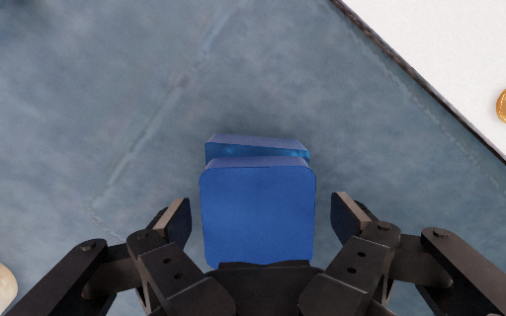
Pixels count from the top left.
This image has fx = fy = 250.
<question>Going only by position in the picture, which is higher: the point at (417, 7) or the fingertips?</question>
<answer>The point at (417, 7)</answer>
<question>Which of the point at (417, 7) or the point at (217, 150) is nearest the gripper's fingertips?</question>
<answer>point at (217, 150)</answer>
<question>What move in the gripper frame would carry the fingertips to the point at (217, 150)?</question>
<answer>Left: 2.6 cm, up: 3.4 cm, forward: 0.6 cm</answer>
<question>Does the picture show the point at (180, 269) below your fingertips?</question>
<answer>Yes</answer>
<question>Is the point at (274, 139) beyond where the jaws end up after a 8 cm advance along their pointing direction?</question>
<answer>No</answer>
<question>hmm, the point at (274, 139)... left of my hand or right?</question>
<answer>right</answer>
